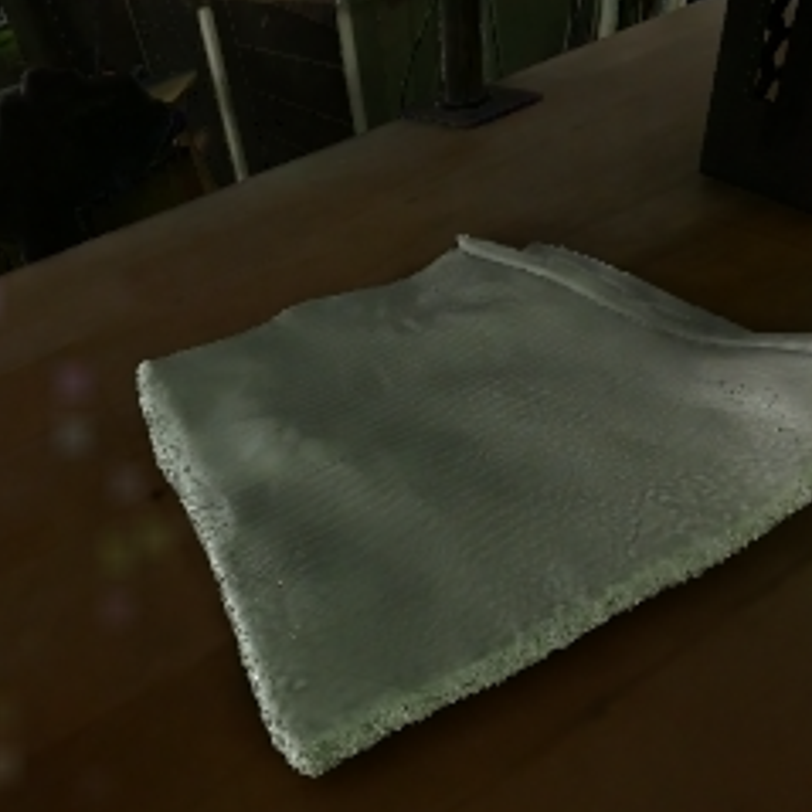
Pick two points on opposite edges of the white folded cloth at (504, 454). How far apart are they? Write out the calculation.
Physical size: about 20.3 cm
Endpoints: (214, 575), (798, 333)
Size in the image = sqrt((798 - 214)^2 + (575 - 333)^2) = 632 px
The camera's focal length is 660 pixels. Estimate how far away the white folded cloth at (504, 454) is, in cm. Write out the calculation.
Depth = focal length * physical size / size in the image = 660 * 20.3 / 632 = 21.2 cm
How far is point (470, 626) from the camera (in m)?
0.17
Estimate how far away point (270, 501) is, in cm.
21.3
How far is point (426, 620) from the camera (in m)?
0.17
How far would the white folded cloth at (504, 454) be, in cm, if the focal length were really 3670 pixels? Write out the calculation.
Depth = focal length * physical size / size in the image = 3670 * 20.3 / 632 = 117.9 cm
